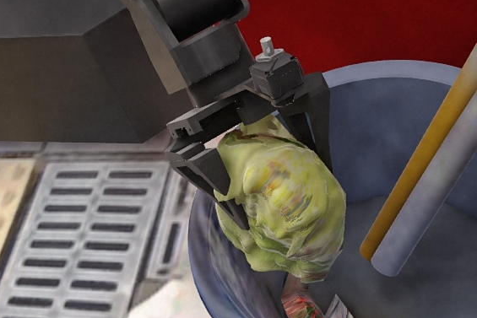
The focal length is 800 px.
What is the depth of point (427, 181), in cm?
69.3
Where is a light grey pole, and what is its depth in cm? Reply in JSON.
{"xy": [396, 257], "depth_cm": 73.2}
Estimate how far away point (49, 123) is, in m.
1.126
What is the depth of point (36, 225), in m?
1.133
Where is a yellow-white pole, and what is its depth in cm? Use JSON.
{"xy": [458, 94], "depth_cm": 65.8}
